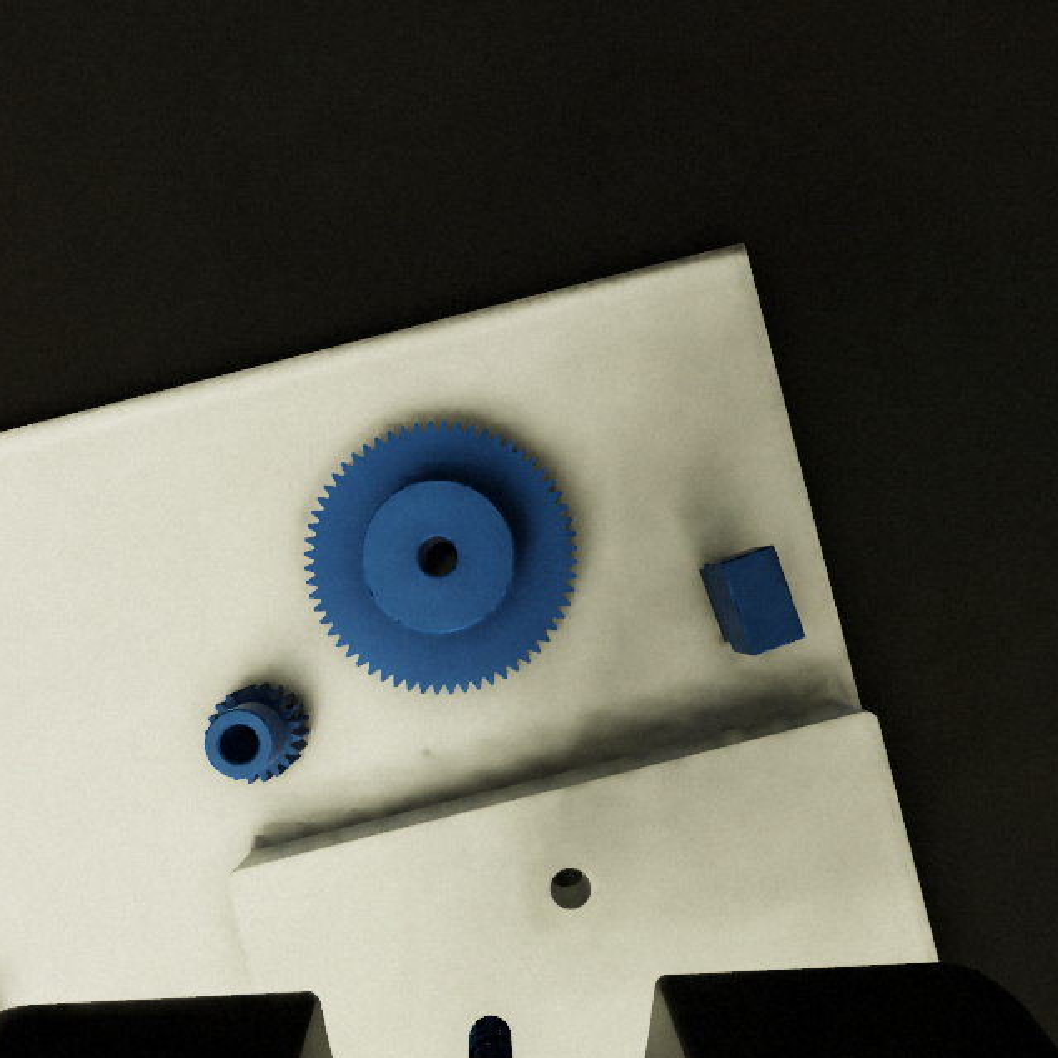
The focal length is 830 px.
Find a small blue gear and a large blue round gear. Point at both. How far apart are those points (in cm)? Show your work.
Small blue gear: at (271, 722), depth ≈ 18.1 cm
Large blue round gear: at (496, 617), depth ≈ 18.8 cm
Gap in the image plane ≈ 5.4 cm
Depth gap = 18.8 − 18.1 = 0.7 cm
Distance = √(gap in the image plane² + depth gap²) = √(5.4² + 0.7²) = 5.4 cm
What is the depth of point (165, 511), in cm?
19.9
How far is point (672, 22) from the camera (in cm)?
20.4
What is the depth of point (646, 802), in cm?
18.5
